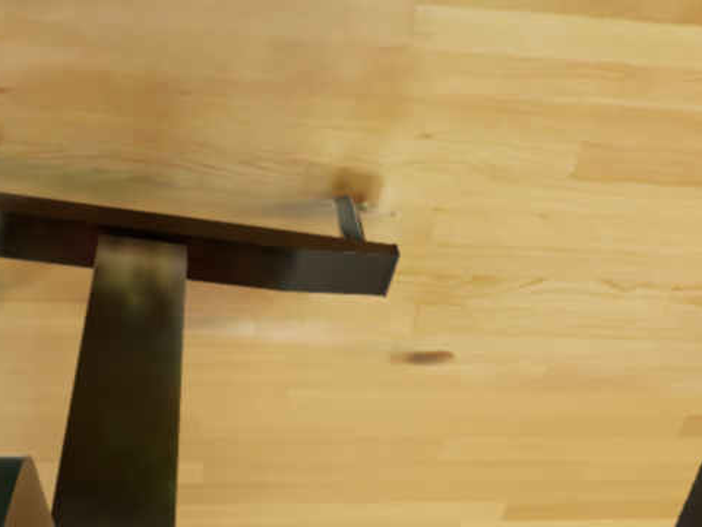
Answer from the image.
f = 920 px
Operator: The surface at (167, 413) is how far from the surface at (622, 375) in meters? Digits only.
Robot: 0.90
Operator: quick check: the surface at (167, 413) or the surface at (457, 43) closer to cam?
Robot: surface at (167, 413)
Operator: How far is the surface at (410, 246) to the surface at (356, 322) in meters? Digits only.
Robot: 0.16
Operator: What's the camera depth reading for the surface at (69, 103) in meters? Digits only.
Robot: 1.11
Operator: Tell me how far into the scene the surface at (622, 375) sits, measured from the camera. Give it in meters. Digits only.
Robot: 1.52
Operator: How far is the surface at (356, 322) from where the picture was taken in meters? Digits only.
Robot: 1.38
